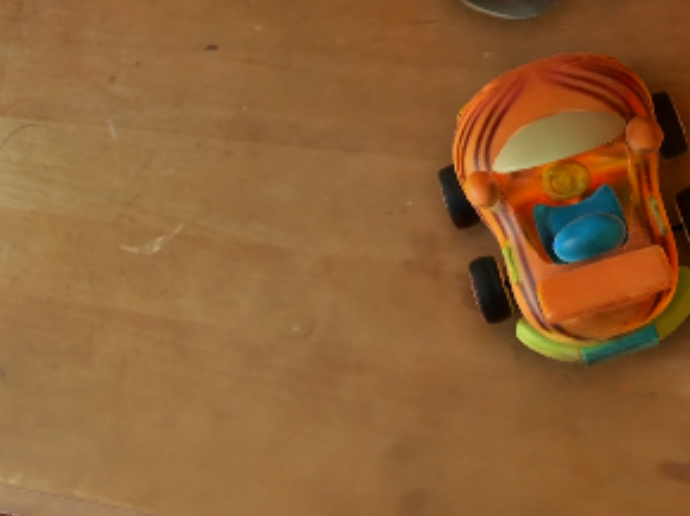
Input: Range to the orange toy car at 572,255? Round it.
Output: 41 cm or so.
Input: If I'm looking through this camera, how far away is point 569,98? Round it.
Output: Close to 42 cm.
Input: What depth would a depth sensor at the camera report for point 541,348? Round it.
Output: The depth is 44 cm.
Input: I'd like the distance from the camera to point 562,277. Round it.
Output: Point 562,277 sits about 40 cm away.
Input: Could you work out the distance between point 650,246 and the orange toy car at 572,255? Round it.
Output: About 3 cm.
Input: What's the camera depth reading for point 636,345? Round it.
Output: 42 cm from the camera.
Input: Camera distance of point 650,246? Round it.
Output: Point 650,246 sits about 41 cm away.
